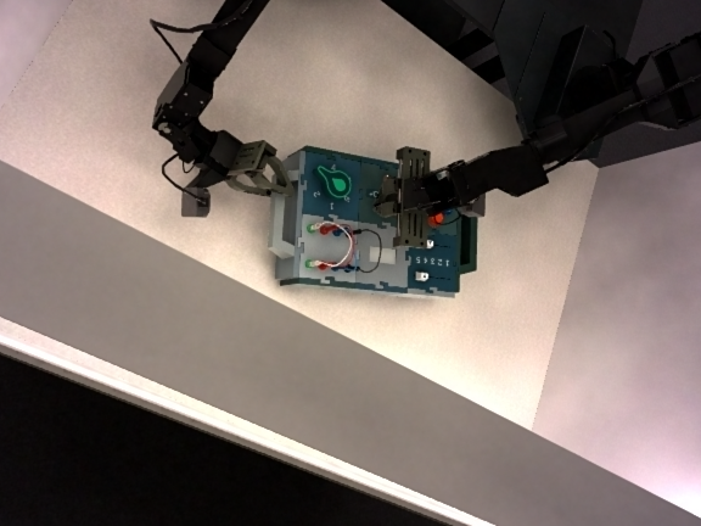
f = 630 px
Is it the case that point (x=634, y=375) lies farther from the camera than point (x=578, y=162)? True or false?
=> False
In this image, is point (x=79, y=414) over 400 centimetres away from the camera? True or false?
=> False
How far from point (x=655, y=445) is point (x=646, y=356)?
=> About 15.8 centimetres
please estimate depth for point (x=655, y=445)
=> About 104.6 centimetres
